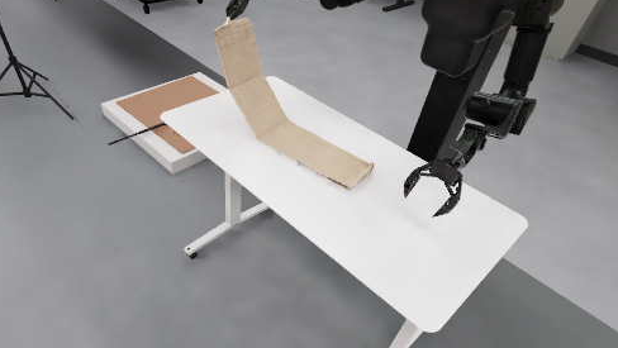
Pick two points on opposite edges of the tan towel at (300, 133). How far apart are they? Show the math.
Real size ~ 68.2 cm
Edge pixels: (214, 34), (349, 190)
Size in pixels = sqrt((349 - 214)**2 + (190 - 34)**2) = 206 px
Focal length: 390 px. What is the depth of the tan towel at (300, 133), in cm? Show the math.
Distance = focal length * real size / size in pixels = 390 * 68.2 / 206 = 129.1 cm
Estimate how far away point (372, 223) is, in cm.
114.4
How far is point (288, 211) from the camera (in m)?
1.150
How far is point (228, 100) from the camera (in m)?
1.581
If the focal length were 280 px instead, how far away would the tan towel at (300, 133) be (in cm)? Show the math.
Distance = focal length * real size / size in pixels = 280 * 68.2 / 206 = 92.7 cm
